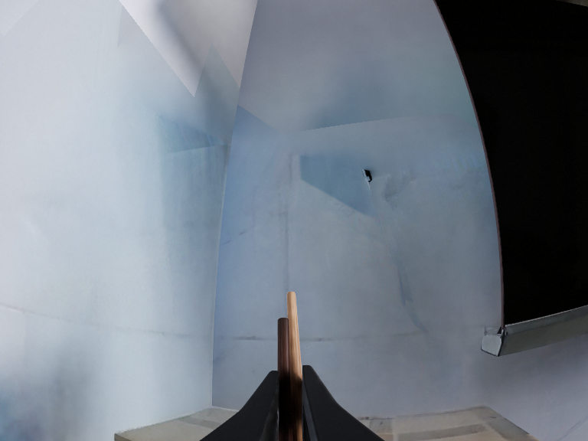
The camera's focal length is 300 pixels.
Please state the horizontal and vertical adjustment that aligns the gripper's axis with the light tan chopstick seen at (292, 306). Answer: right by 0.0 inches; up by 0.8 inches
By how much, and which way, is the point at (534, 82) off to the side of the gripper? Answer: right by 8.1 inches
Q: how far are the fingertips from the point at (479, 43)? Answer: 11.3 inches
how far ahead of the gripper tips is the light tan chopstick seen at (292, 306) along its axis Answer: 0.8 inches
Work out how much the end effector should move sideways and vertically to point at the point at (546, 167). Answer: right by 7.8 inches; up by 3.2 inches
Where is the point at (534, 82) vertically relative to where my hand is pointing, in the wrist camera image? Answer: up by 6.1 inches
